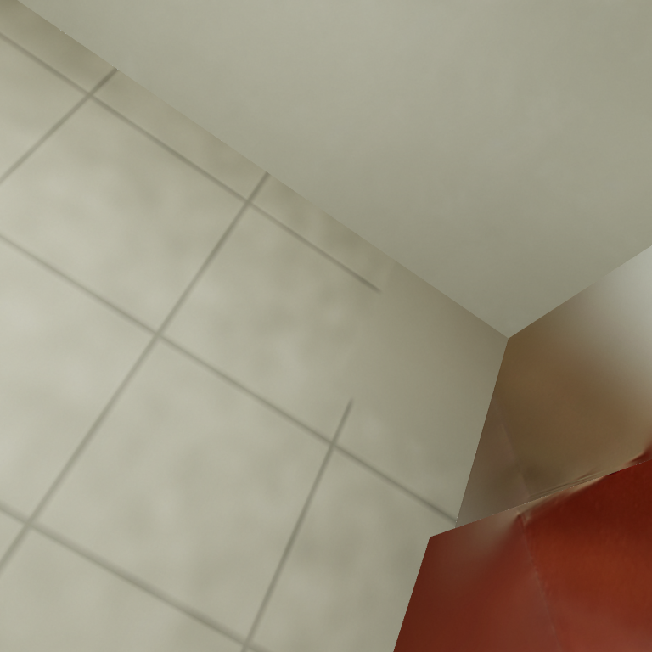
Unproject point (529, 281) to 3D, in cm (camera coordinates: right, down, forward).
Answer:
(51.2, -11.2, 179.7)

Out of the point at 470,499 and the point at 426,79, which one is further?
the point at 470,499

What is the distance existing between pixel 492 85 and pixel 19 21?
1.129m

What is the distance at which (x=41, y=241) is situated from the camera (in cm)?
148.6

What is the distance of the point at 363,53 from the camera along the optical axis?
4.909ft

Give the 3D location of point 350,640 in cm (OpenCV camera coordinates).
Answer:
(4.8, 62.1, 141.0)

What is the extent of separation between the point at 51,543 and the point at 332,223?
102.9cm

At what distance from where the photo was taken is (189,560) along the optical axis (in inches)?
52.75

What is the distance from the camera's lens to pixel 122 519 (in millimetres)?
1318

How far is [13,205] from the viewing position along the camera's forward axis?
4.902 ft

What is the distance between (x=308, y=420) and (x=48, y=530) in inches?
22.68

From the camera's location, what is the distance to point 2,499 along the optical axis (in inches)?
48.97

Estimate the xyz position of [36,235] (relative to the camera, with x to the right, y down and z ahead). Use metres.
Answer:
(-0.604, -0.188, 1.487)

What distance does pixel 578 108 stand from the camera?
1413 mm

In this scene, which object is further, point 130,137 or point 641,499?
point 130,137

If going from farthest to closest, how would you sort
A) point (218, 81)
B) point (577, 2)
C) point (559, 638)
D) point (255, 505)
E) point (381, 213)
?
point (381, 213) → point (218, 81) → point (255, 505) → point (577, 2) → point (559, 638)

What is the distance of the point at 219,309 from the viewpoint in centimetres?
160.7

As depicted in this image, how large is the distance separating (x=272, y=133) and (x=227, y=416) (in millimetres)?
710

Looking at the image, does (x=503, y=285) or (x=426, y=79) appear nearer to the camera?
(x=426, y=79)

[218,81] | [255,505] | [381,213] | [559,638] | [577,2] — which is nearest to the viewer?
[559,638]

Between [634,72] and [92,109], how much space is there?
3.886 feet

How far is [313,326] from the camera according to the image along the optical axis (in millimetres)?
1702

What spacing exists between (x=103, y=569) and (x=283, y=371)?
1.848 feet
